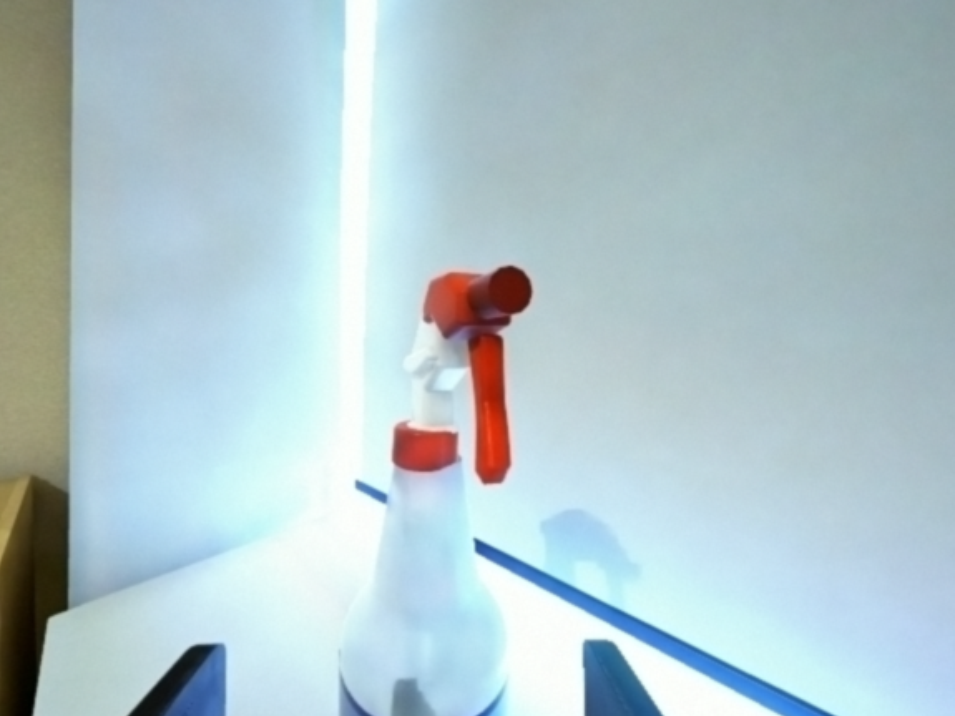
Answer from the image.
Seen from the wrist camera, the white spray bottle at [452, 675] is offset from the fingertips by 14 mm right.
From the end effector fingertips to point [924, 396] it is 314 mm.
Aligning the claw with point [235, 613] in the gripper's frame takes 209 mm left and 190 mm down.
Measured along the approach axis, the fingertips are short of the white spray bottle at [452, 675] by 45 mm.
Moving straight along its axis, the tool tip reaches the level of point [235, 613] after 279 mm.
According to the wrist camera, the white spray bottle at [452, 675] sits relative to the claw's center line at 49 mm down.
